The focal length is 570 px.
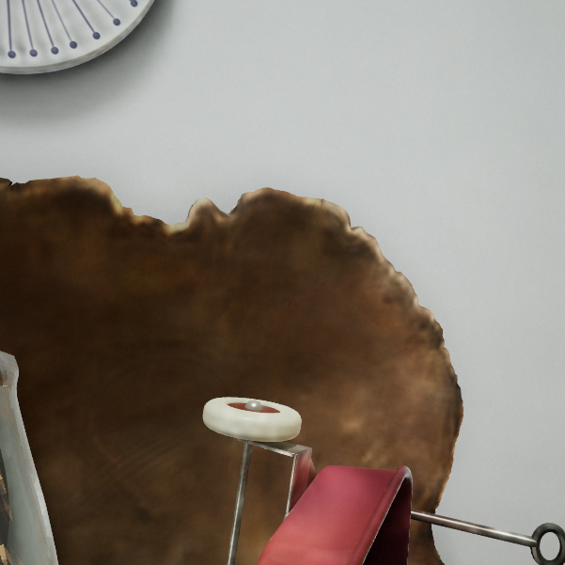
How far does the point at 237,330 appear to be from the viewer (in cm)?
18.3

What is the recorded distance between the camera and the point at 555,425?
0.265m

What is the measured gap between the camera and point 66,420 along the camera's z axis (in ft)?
0.597

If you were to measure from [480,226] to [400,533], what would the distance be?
14.7 centimetres

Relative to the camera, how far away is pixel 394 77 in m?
0.222

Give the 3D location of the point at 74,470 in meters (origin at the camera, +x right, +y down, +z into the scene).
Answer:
(-0.069, 0.062, 0.188)

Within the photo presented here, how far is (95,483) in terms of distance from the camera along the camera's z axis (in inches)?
7.55

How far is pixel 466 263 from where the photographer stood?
0.791ft

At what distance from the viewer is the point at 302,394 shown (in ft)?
0.652

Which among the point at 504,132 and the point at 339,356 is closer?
the point at 339,356

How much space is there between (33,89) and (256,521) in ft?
0.556

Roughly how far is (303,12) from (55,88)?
0.300 ft

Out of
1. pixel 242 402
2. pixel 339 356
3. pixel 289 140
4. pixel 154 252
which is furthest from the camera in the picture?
pixel 289 140

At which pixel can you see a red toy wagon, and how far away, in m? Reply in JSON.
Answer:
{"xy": [344, 534], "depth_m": 0.104}

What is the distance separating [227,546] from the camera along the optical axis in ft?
0.696

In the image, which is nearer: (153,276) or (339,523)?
(339,523)

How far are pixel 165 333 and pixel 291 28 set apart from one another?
11.9cm

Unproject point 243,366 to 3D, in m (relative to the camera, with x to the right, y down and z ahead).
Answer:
(-0.013, 0.028, 0.192)
